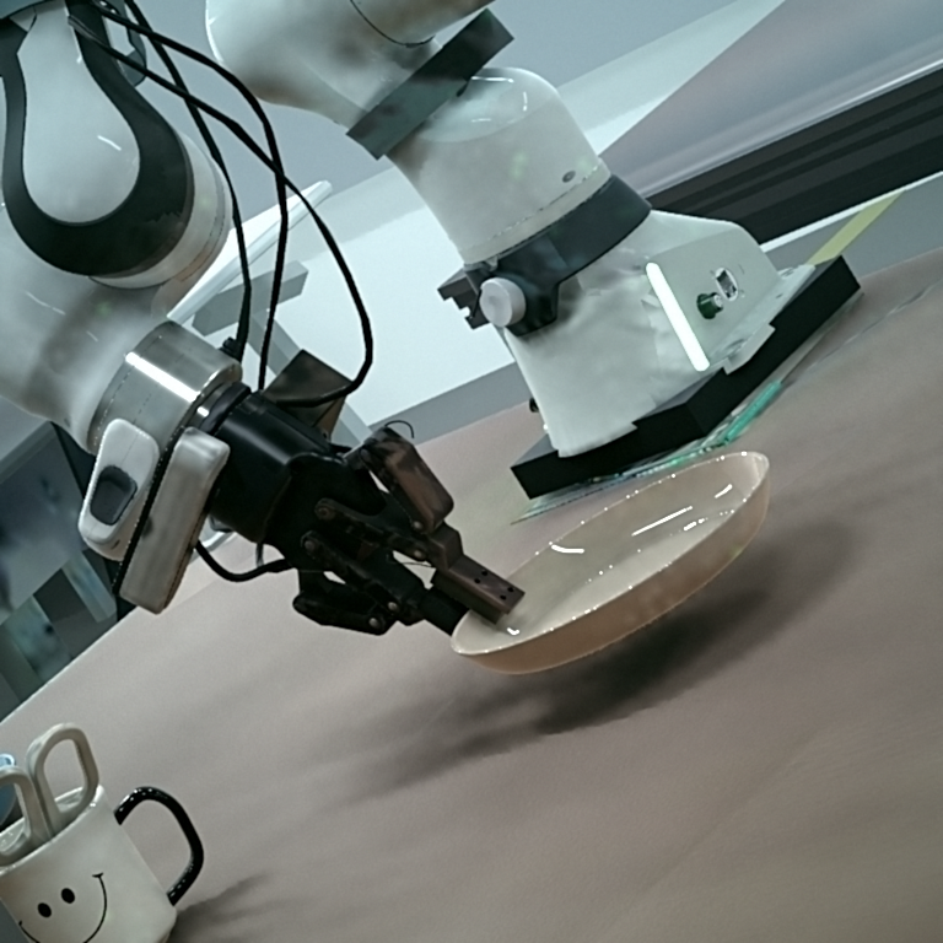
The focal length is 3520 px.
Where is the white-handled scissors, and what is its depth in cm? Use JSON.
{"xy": [33, 786], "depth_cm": 184.5}
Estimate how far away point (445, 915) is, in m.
1.683
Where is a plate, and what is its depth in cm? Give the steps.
Location: (651, 567)
Edge pixels: (470, 660), (769, 480)
Size in the image = sqrt((769 - 470)^2 + (660 - 480)^2) = 349 px
True size ≈ 18.2 cm
Distance from the camera = focal length * true size / size in the image = 3520 * 18.2 / 349 = 183.6 cm
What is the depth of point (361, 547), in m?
1.943
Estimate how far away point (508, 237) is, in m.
2.252
